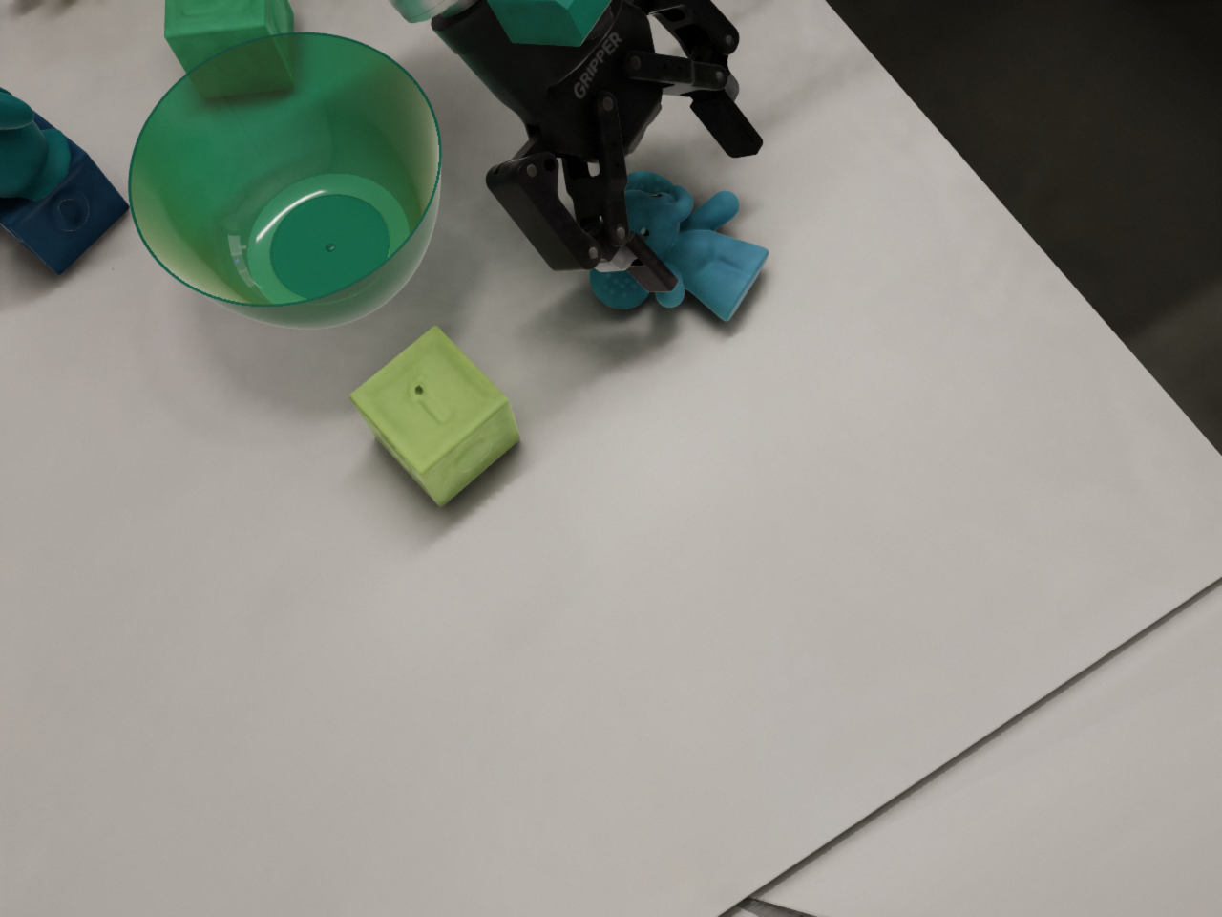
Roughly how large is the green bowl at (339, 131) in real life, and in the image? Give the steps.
Physical size ~ 15.6 cm
Edges: (137, 138), (437, 213)
Apparent size = sqrt((437 - 137)**2 + (213 - 138)**2) = 309 px
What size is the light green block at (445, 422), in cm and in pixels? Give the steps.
Physical size ~ 7.3 cm
Edges: (391, 360), (485, 468)
Apparent size = sqrt((485 - 391)**2 + (468 - 360)**2) = 143 px
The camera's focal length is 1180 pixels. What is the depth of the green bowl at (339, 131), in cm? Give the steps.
Depth = focal length * physical size / apparent size = 1180 * 15.6 / 309 = 59.6 cm
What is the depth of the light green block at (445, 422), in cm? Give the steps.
Depth = focal length * physical size / apparent size = 1180 * 7.3 / 143 = 60.2 cm
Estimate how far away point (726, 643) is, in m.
0.561
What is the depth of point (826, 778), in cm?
53.9
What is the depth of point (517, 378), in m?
0.611
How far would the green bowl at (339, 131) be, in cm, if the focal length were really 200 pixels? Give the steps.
Depth = focal length * physical size / apparent size = 200 * 15.6 / 309 = 10.1 cm
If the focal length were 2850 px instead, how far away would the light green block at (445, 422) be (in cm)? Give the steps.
Depth = focal length * physical size / apparent size = 2850 * 7.3 / 143 = 145.5 cm
